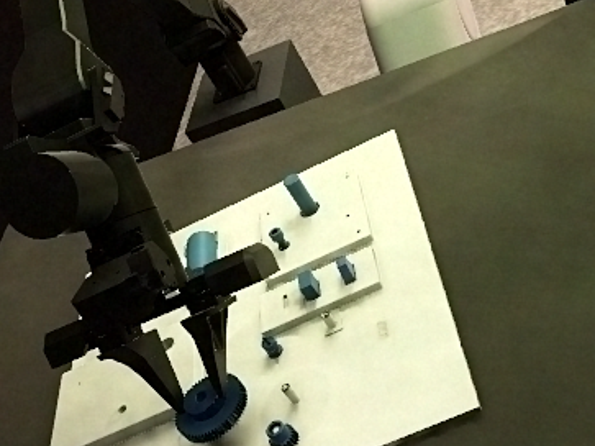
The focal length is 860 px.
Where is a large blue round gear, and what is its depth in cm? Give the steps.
Location: (220, 418)
Endpoints: (183, 436), (239, 380)
Apparent span = sqrt((239 - 183)^2 + (436 - 380)^2) = 79 px
Physical span: about 6.1 cm
Depth = focal length * physical span / apparent span = 860 * 6.1 / 79 = 66.4 cm
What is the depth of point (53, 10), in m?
0.673
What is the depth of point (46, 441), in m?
0.820
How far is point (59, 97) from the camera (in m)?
0.631
